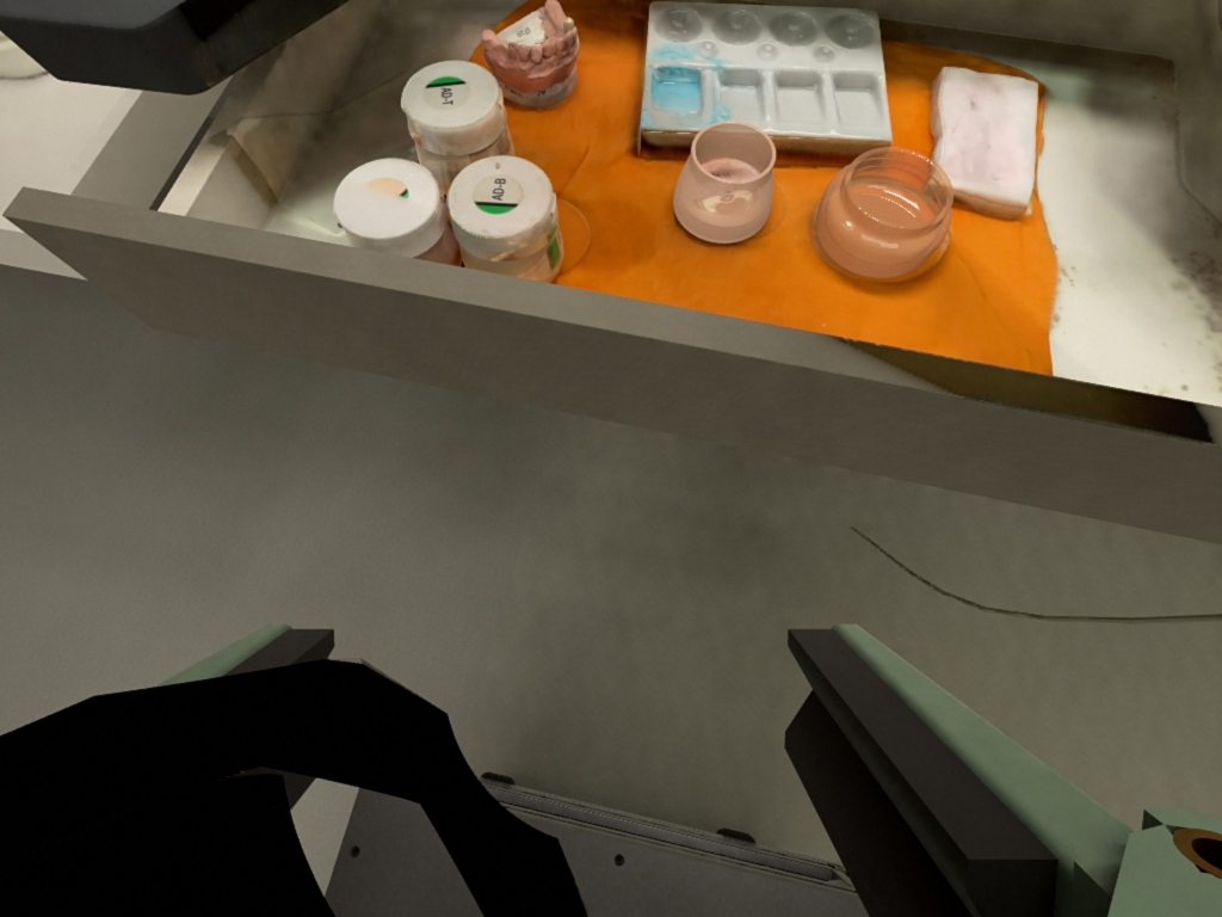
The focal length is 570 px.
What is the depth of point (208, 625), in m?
0.987
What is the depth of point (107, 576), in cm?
101.6
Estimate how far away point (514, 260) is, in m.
0.323
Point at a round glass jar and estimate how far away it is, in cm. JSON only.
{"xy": [866, 226], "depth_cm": 32.9}
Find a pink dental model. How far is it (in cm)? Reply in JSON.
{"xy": [535, 80], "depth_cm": 38.8}
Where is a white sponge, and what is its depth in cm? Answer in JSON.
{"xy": [994, 105], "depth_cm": 39.5}
